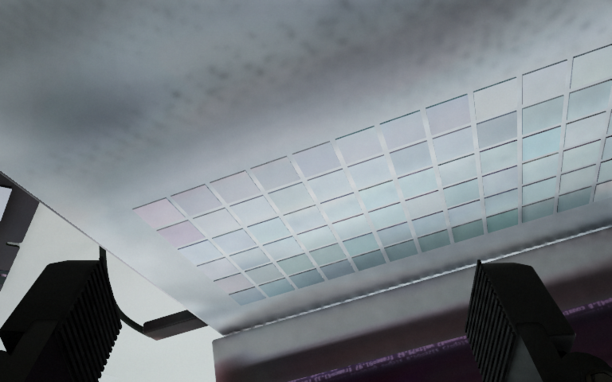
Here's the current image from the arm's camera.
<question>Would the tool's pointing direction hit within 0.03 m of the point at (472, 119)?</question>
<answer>no</answer>
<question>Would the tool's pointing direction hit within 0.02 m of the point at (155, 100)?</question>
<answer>no</answer>
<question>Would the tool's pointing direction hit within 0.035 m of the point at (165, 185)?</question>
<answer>no</answer>
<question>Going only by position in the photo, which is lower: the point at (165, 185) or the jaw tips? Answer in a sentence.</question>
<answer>In the photo, the jaw tips appear lower than the point at (165, 185).</answer>
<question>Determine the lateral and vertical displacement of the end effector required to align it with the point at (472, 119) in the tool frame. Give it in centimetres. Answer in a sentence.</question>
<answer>The in-plane displacement from the gripper axis to the point at (472, 119) amounts to 6.9 cm right and 1.5 cm down.</answer>
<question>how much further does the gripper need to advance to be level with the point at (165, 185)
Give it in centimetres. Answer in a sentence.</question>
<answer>Moving straight along its axis, the tool tip reaches the level of the point at (165, 185) after 10.8 cm.</answer>
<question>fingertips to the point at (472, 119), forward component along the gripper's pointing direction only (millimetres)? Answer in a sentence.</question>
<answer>The remaining forward travel before the fingers are even with the point at (472, 119) is 117 mm.</answer>
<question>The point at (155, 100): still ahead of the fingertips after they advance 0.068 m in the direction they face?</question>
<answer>yes</answer>
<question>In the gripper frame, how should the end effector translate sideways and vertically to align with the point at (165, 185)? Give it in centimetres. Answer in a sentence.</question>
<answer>To center the point at (165, 185) on the tool axis, the gripper moves 5.5 cm left and 4.0 cm down.</answer>
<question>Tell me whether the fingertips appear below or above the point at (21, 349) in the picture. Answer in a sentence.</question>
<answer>In the picture, the fingertips are above the point at (21, 349).</answer>
